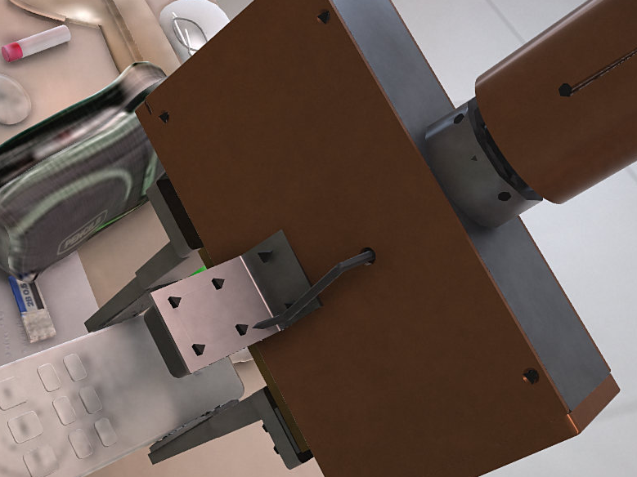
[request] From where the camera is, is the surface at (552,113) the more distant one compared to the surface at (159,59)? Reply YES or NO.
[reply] NO
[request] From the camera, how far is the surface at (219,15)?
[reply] about 98.1 centimetres
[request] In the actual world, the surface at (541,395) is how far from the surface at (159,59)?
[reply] about 71.9 centimetres
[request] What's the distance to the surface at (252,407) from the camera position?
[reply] about 32.5 centimetres
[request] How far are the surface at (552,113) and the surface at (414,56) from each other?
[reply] about 6.8 centimetres
